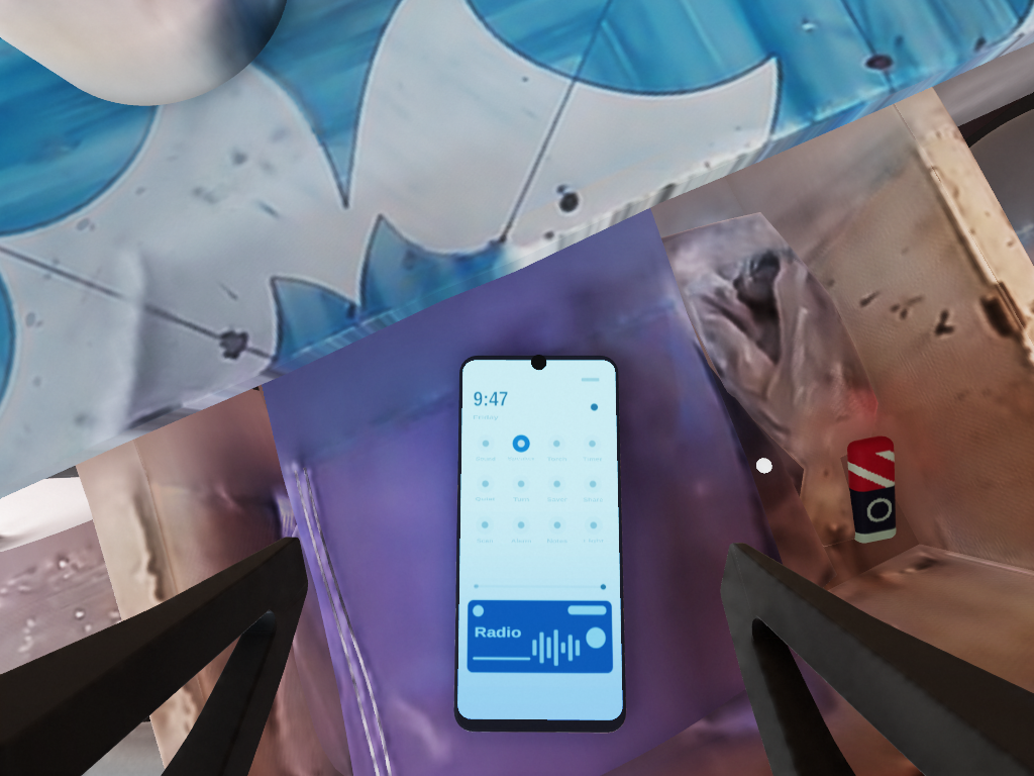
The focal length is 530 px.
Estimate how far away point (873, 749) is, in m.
0.18
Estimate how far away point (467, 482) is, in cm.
23.0
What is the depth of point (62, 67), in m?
0.15
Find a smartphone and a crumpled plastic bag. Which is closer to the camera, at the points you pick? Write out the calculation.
Smartphone: at (510, 474), depth ~ 23.0 cm
Crumpled plastic bag: at (776, 309), depth ~ 26.3 cm
Comparison: 23.0 < 26.3
Closer: smartphone
